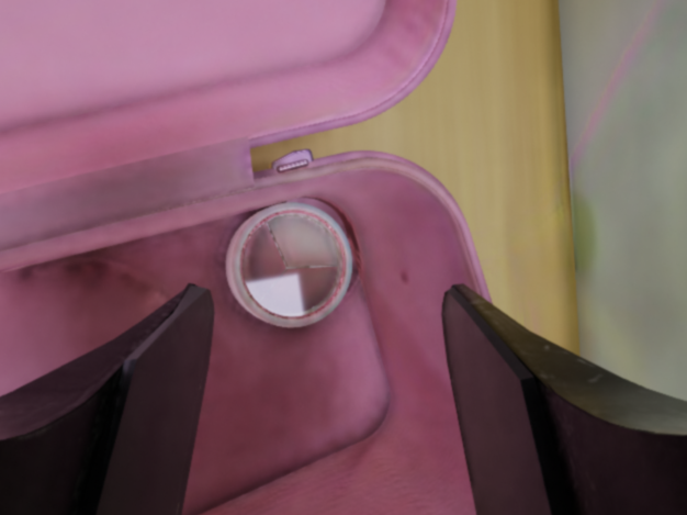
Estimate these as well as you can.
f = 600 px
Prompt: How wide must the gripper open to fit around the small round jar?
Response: roughly 4.9 cm

